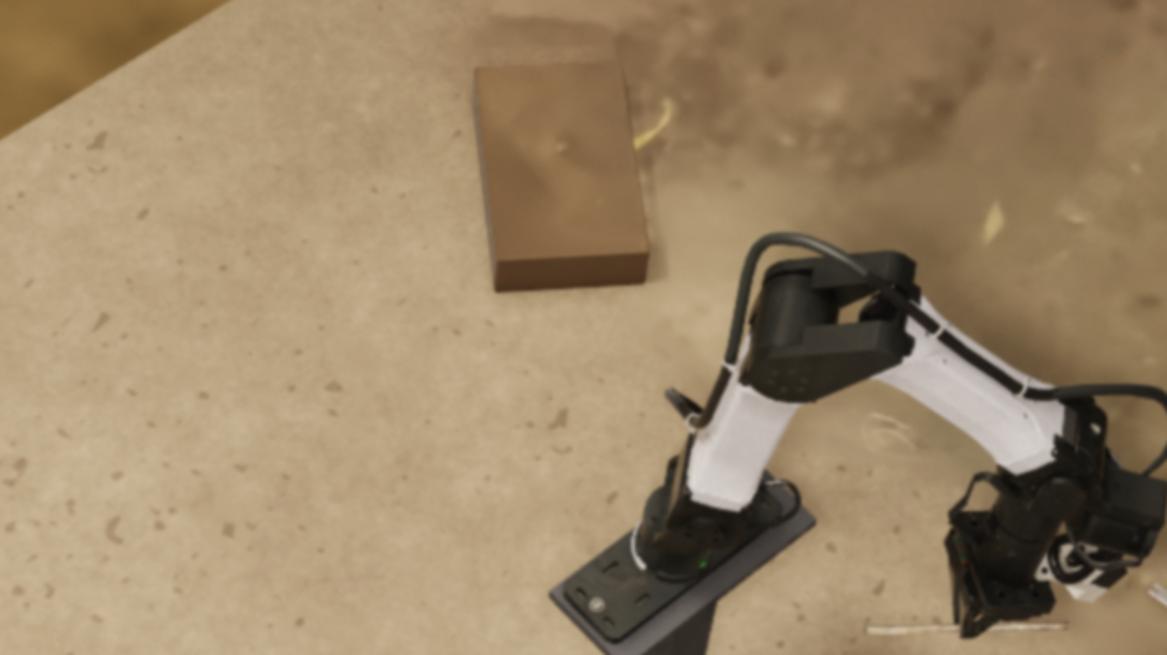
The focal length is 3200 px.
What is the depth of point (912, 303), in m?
2.375
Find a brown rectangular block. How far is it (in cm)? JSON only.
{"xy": [540, 174], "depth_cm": 316.6}
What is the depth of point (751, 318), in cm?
245.1
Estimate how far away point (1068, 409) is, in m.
2.495
